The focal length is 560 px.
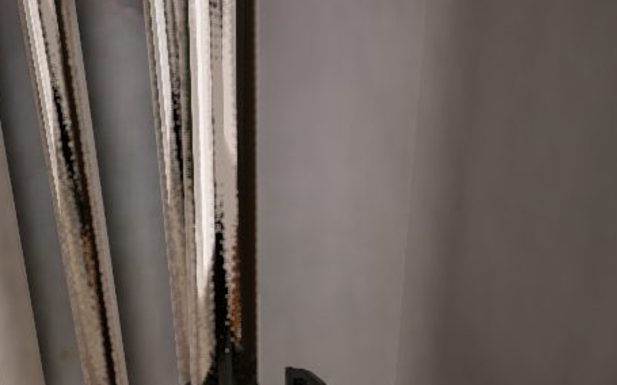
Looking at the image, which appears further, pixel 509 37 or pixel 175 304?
pixel 175 304

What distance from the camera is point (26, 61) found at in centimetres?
17.9

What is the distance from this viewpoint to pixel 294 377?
12.9 cm

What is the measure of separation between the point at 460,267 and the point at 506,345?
0.032m

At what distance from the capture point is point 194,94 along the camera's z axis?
10.6 centimetres

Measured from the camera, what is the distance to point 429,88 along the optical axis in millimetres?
171

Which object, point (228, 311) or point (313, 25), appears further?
point (313, 25)

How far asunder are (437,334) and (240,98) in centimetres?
11.5

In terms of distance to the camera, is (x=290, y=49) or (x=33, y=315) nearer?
(x=290, y=49)

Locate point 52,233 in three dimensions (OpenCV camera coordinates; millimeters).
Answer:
(-93, 15, 199)

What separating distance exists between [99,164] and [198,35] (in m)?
0.104

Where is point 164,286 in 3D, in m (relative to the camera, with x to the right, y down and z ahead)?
(-0.054, 0.035, 0.208)

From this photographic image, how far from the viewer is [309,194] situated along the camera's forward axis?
0.638 ft

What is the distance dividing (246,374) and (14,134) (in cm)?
12.4

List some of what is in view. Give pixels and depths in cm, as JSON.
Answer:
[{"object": "metallic pole", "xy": [233, 133], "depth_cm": 10.7}]

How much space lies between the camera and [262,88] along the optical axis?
0.600 feet

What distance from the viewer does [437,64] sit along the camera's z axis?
167mm

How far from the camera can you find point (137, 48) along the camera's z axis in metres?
0.178
